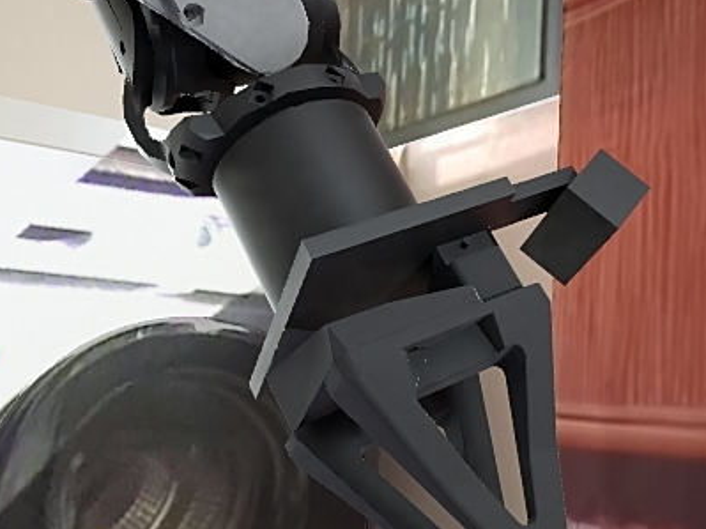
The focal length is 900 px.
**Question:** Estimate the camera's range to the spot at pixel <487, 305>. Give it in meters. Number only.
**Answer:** 0.248

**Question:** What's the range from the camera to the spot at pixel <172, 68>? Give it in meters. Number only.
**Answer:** 0.296

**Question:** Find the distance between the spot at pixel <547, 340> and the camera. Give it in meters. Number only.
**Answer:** 0.252

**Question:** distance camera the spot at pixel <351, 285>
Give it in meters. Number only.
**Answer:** 0.257

